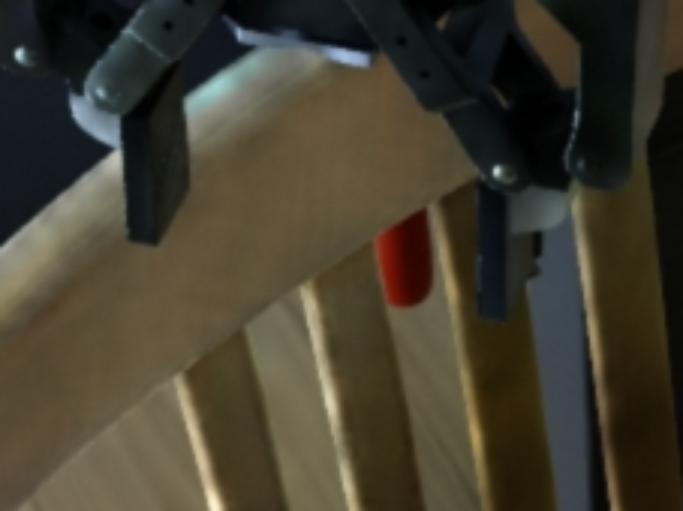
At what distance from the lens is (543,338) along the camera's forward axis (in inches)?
54.98

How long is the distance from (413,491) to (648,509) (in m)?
0.109

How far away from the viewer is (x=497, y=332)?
3.393 feet

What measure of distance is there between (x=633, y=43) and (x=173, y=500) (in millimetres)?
1223

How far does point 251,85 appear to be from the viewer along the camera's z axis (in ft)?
3.048

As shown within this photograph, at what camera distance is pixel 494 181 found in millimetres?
731

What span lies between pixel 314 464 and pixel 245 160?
989mm

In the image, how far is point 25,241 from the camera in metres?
0.906

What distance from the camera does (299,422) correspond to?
192.2 centimetres

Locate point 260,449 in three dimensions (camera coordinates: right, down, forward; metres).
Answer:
(-0.023, 0.055, 0.996)

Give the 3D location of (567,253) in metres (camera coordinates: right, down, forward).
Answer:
(0.084, -0.001, 1.315)

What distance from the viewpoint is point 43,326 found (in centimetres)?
90.0

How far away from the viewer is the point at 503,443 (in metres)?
1.068

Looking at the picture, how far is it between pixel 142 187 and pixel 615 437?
1.188 feet

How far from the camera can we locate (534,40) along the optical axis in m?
0.967

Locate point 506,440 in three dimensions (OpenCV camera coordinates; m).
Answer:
(0.050, 0.056, 1.068)
